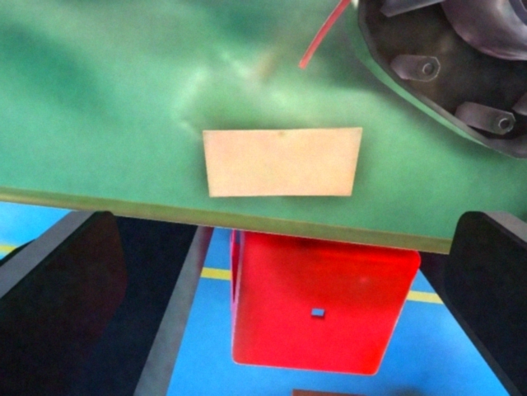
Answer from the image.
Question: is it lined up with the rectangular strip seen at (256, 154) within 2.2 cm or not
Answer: Yes.

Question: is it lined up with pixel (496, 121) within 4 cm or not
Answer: No.

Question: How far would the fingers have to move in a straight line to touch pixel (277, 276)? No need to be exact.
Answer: Looks like 43 cm.

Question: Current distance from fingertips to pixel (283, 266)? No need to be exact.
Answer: About 42 cm.

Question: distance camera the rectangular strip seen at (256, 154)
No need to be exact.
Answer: Roughly 11 cm.

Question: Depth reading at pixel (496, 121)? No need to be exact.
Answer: It's about 9 cm away.

